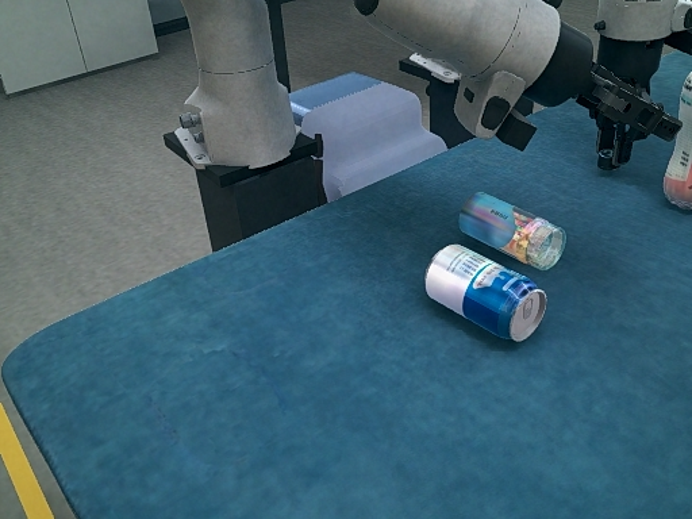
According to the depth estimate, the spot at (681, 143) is 32.9 in from the camera.
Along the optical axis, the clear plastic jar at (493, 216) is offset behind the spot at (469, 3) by 8.9 in.
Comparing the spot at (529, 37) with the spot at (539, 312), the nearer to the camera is the spot at (529, 37).
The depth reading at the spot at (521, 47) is 23.8 in.
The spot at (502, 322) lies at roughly 26.3 in from the camera.
